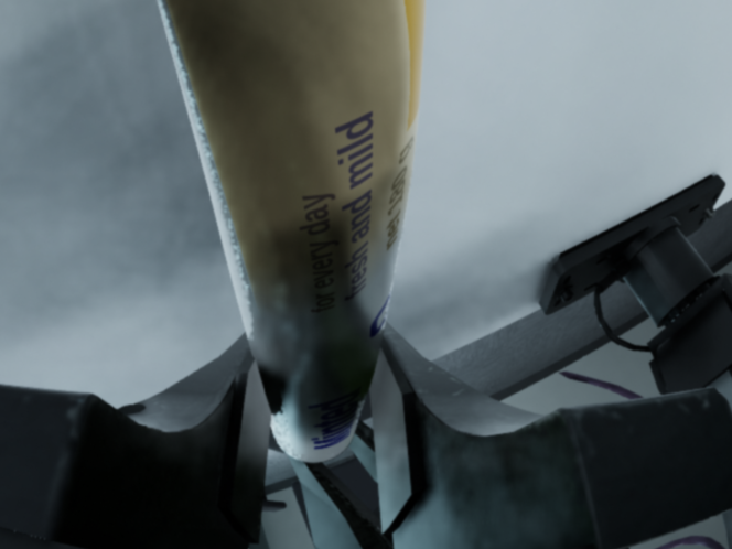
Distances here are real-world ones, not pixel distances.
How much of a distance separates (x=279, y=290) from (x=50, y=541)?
4.5 centimetres

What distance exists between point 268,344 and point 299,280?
0.023 metres

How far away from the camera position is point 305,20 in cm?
3.5

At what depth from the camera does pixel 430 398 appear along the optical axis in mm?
83

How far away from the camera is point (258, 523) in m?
0.108

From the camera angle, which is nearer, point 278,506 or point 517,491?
point 517,491

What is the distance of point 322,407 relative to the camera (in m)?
0.114

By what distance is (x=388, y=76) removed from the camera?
0.046 meters

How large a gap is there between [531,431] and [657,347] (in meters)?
0.342

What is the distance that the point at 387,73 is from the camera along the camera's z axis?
4.5cm

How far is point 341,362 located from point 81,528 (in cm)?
6.7

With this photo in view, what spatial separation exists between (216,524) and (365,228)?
5.7 cm

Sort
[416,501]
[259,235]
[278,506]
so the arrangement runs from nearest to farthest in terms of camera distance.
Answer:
[259,235], [416,501], [278,506]

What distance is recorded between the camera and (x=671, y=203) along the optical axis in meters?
0.315

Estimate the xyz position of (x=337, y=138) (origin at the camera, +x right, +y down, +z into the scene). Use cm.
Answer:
(-0.3, -1.4, 4.6)

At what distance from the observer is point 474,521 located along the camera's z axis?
0.053 m

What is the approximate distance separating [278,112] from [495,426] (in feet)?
0.163

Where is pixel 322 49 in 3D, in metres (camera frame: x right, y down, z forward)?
(-0.003, -0.020, 0.038)

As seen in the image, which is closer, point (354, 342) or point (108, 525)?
point (108, 525)

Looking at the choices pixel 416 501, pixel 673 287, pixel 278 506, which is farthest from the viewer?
pixel 278 506

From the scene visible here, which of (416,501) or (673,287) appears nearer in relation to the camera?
(416,501)

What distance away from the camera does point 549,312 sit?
35.6 cm

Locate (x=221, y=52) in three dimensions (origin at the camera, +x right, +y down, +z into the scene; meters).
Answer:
(-0.011, -0.018, 0.033)
